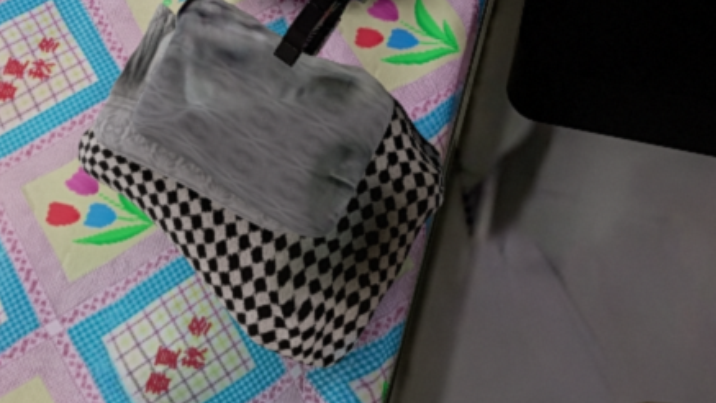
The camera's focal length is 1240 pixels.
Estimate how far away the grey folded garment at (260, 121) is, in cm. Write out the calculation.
Actual span ≈ 31.9 cm
Edge pixels: (131, 54), (363, 174)
Apparent span = √((363 − 131)² + (174 − 54)²) = 261 px
Distance = focal length × actual span / apparent span = 1240 × 31.9 / 261 = 151.6 cm
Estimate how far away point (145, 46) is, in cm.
152.8
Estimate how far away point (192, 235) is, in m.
1.505
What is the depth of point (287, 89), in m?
1.521
